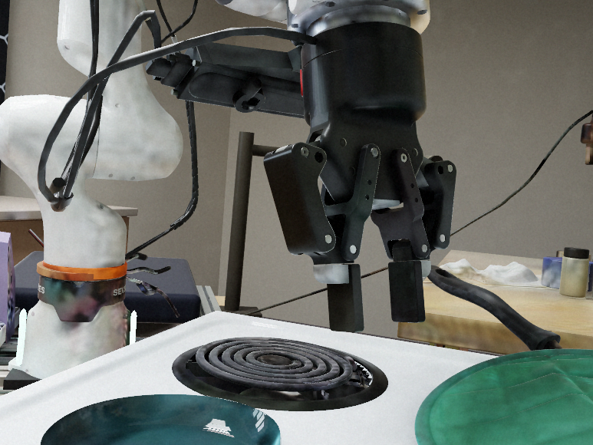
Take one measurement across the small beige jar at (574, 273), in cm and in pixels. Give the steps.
True size ~ 9.3 cm
Edges: (572, 296), (577, 247)
Size in the image = sqrt((577 - 572)**2 + (296 - 247)**2) = 49 px
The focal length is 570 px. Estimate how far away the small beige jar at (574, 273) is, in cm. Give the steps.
Depth = focal length * true size / size in the image = 570 * 9.3 / 49 = 108.2 cm
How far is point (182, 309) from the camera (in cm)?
111.1
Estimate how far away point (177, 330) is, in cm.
60.3
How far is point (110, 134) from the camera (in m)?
0.763
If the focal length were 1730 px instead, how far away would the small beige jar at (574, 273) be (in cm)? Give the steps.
Depth = focal length * true size / size in the image = 1730 * 9.3 / 49 = 328.3 cm
